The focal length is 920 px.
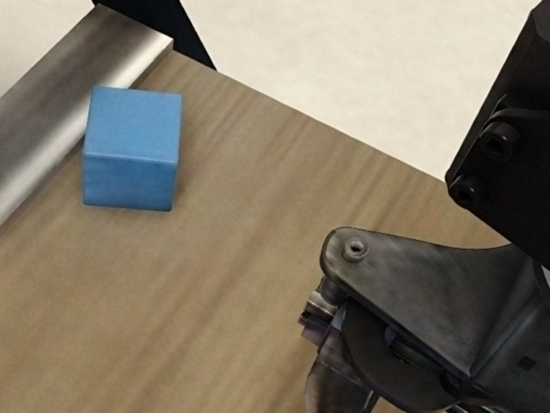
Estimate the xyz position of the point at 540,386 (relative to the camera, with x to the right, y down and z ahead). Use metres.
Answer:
(0.047, 0.032, 0.162)

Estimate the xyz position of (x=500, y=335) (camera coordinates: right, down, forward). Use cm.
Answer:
(3.9, 2.2, 16.0)

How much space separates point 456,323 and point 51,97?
0.650ft

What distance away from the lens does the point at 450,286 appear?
0.183 metres

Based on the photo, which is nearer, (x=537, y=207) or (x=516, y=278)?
(x=537, y=207)

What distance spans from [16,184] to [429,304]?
6.83 inches

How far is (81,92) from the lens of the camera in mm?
332

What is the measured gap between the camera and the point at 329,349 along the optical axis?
0.189 meters

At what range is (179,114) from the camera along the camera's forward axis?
11.97 inches

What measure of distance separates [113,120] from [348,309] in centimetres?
13.9

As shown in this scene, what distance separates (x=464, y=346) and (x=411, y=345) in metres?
0.023

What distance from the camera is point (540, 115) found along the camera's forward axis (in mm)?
111

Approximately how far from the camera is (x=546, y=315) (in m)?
0.147

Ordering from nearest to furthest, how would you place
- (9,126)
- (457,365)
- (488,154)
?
1. (488,154)
2. (457,365)
3. (9,126)

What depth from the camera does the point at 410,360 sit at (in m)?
0.192

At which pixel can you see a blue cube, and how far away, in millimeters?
[119,124], 298 millimeters

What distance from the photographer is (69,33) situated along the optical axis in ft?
1.135

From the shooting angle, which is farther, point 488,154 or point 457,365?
point 457,365
